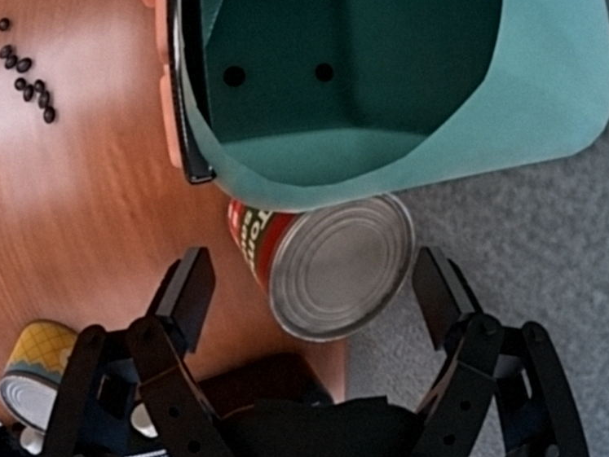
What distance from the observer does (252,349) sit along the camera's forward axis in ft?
0.668

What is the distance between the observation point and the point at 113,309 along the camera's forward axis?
0.145 meters

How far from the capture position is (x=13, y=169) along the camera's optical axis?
0.298 feet

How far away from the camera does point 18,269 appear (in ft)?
0.348

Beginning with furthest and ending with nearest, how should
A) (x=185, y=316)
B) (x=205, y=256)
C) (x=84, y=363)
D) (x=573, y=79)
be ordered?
1. (x=205, y=256)
2. (x=185, y=316)
3. (x=84, y=363)
4. (x=573, y=79)

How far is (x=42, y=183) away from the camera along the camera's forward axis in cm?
10.3

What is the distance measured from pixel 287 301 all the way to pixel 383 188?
0.266ft

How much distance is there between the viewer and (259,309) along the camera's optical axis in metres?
0.193

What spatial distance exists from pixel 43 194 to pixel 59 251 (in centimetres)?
3.6

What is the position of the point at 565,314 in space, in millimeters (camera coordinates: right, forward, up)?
(96, 65, -31)

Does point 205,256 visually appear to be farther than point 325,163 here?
Yes

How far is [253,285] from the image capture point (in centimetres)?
18.4

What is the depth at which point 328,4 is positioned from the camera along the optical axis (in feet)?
0.436

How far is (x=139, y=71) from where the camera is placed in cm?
11.0

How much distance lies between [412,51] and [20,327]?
299 mm

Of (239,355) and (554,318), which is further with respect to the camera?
(239,355)

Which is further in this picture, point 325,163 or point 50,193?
point 50,193

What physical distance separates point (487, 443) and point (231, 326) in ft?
0.624

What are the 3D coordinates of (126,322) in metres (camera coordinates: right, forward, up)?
(-0.120, 0.152, -0.063)

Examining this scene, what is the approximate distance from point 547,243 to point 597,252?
0.021m

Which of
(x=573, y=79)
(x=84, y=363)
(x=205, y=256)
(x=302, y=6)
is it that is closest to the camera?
(x=573, y=79)

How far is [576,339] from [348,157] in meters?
0.107

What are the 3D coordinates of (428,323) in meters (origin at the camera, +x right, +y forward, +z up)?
(0.047, 0.093, -0.036)
